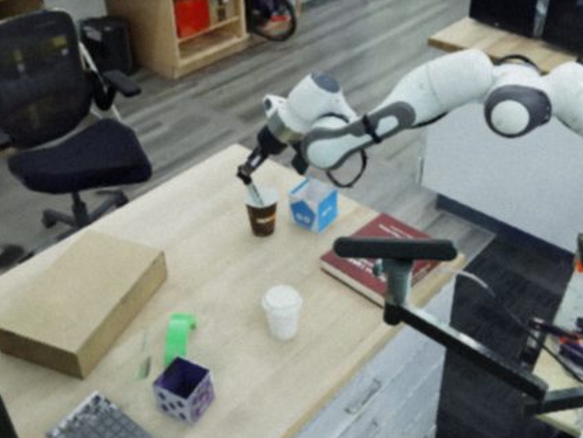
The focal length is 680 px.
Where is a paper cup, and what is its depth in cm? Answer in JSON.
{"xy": [267, 218], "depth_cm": 169.3}
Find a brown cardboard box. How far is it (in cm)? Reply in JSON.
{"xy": [54, 322], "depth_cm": 137.9}
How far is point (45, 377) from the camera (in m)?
1.366
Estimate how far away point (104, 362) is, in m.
1.396
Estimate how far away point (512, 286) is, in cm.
279.4
